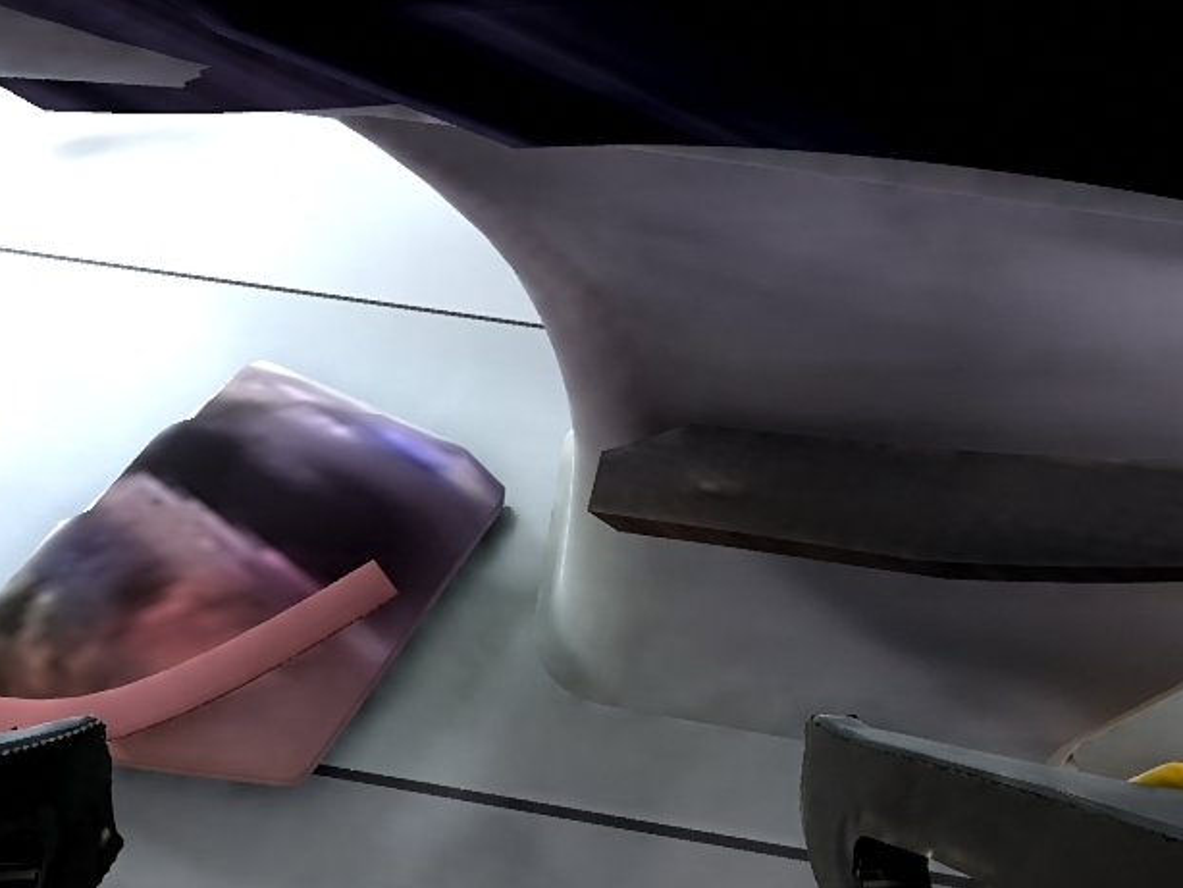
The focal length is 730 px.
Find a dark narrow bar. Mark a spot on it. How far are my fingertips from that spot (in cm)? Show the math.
Where the fingertips would meet: at (457, 773), depth ~ 8.0 cm
Dark narrow bar: at (997, 522), depth ~ 9.7 cm
Forward = object depth - fingertip depth = 9.7 - 8.0 = 1.7 cm
Right of the fingertips ~ 7.1 cm
Down from the fingertips ~ -2.8 cm
Total distance = sqrt(forward**2 + right**2 + down**2) = sqrt(1.7**2 + 7.1**2 + (-2.8)**2) = 7.8 cm
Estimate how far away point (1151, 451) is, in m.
0.10
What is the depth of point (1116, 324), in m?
0.09
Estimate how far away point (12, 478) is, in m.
0.22
